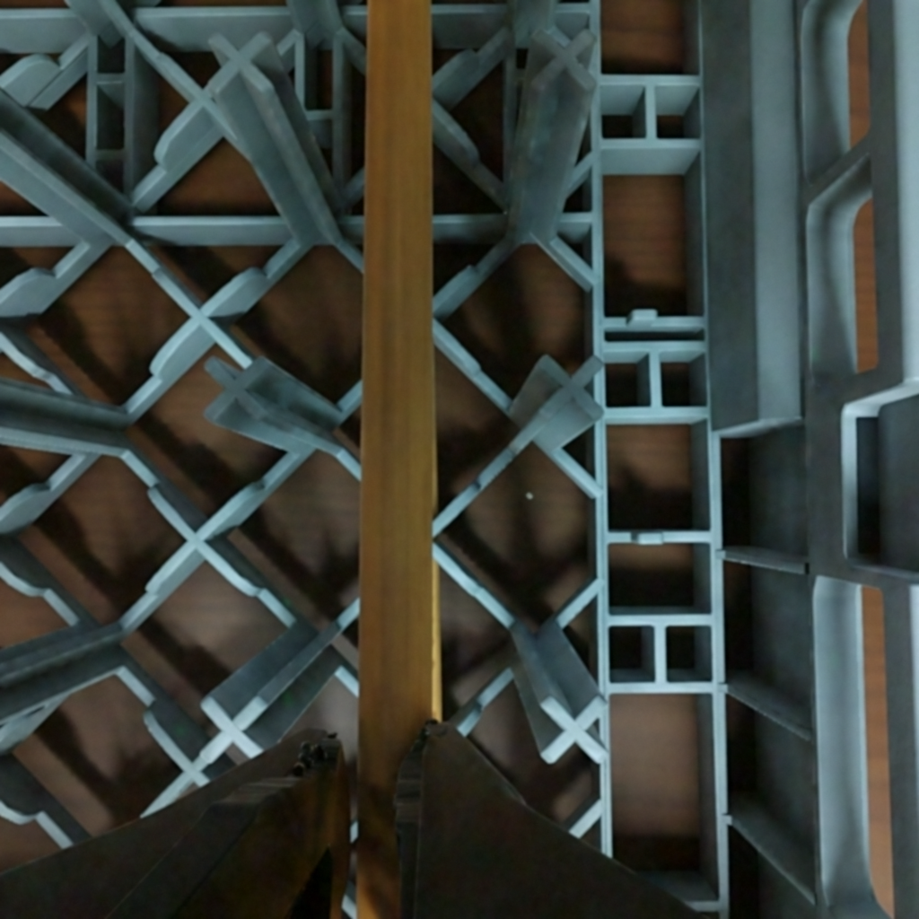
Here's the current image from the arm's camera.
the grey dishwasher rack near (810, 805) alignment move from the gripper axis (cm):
right 8 and down 6
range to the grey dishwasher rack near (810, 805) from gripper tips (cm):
13
